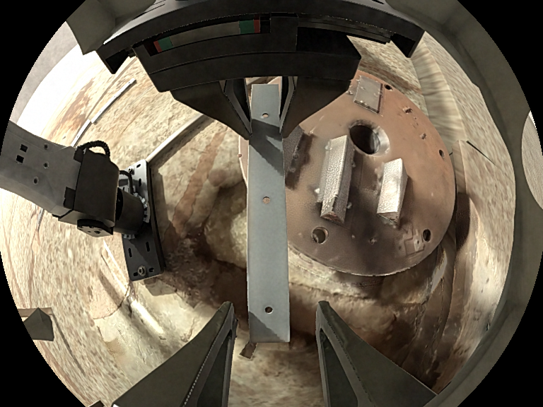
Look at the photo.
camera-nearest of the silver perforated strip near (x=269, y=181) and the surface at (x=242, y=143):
the silver perforated strip near (x=269, y=181)
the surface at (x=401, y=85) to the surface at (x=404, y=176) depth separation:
17.0 cm
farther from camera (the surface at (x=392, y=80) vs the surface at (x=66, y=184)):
the surface at (x=392, y=80)
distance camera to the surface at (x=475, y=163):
18.3 cm
